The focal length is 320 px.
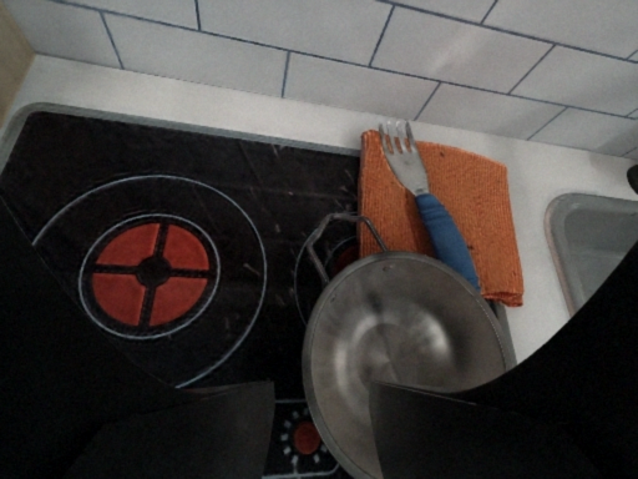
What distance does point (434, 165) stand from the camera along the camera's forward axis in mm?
207

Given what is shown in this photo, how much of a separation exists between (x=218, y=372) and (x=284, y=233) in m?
0.075

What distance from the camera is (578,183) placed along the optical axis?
251 mm

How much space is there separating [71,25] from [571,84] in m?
0.301

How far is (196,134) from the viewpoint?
0.606 ft

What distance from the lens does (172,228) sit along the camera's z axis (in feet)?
0.527

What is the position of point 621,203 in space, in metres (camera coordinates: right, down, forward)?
(0.235, -0.028, 0.245)

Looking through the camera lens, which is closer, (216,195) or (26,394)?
(26,394)

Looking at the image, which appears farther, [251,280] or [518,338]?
[518,338]

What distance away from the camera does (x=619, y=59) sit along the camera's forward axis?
0.189 m

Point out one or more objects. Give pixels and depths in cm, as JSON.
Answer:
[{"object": "blue-handled fork", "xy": [413, 174], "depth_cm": 19.8}]

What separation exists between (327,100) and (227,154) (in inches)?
3.23

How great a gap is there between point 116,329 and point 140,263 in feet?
0.101

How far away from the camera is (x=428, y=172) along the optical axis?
0.203 meters

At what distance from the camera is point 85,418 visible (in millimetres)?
27

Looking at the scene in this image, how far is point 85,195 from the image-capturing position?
15.7 centimetres

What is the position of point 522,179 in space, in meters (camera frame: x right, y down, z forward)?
(0.154, -0.046, 0.239)

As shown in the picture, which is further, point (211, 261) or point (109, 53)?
point (109, 53)
